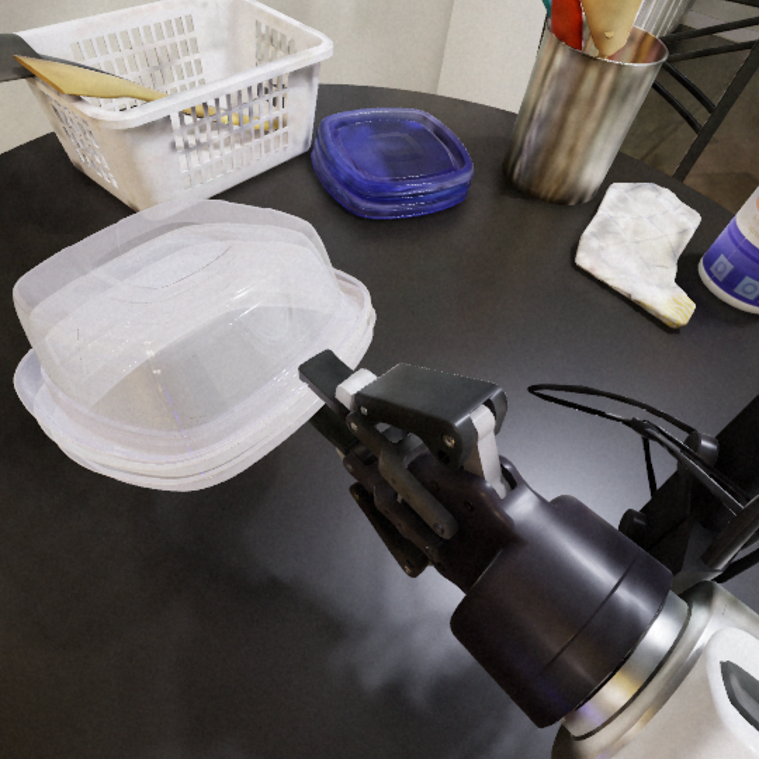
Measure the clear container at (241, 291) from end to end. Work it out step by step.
Actual span ≈ 17.8 cm
Endpoints: (26, 407), (327, 253)
Span in pixels = √((327 − 26)² + (407 − 253)²) = 338 px
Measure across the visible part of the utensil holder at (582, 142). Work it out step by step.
Actual span ≈ 12.7 cm
Endpoints: (524, 93), (630, 126)
Span in pixels = √((630 − 524)² + (126 − 93)²) = 111 px
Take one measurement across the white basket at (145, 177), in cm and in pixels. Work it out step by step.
Actual span ≈ 28.3 cm
Endpoints: (53, 128), (320, 70)
Span in pixels = √((320 − 53)² + (128 − 70)²) = 273 px
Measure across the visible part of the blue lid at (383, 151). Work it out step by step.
Actual span ≈ 17.8 cm
Endpoints: (322, 151), (468, 151)
Span in pixels = 468 − 322 = 146 px
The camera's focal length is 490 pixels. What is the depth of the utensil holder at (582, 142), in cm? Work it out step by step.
Distance from the camera = focal length × actual span / span in pixels = 490 × 12.7 / 111 = 56.1 cm
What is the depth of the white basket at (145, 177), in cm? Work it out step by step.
Distance from the camera = focal length × actual span / span in pixels = 490 × 28.3 / 273 = 50.8 cm
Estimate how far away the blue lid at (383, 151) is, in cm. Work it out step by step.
Distance from the camera = focal length × actual span / span in pixels = 490 × 17.8 / 146 = 59.7 cm
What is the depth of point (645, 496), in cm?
40.4
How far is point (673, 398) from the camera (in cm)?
46.8
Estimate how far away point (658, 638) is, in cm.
15.9
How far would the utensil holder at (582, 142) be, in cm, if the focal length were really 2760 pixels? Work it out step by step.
Distance from the camera = focal length × actual span / span in pixels = 2760 × 12.7 / 111 = 315.8 cm
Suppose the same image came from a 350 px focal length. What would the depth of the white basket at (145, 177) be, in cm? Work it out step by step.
Distance from the camera = focal length × actual span / span in pixels = 350 × 28.3 / 273 = 36.3 cm
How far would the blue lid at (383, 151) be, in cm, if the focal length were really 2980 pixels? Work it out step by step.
Distance from the camera = focal length × actual span / span in pixels = 2980 × 17.8 / 146 = 363.3 cm
